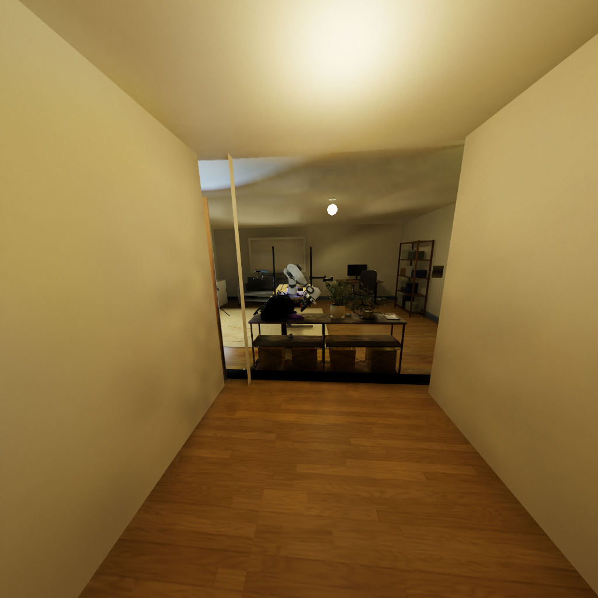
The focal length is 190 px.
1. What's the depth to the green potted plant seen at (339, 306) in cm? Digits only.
221
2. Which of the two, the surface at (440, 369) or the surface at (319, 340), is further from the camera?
surface at (319, 340)
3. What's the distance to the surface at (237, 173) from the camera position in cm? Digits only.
219
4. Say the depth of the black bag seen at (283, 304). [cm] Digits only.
218
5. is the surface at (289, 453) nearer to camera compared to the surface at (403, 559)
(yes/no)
no
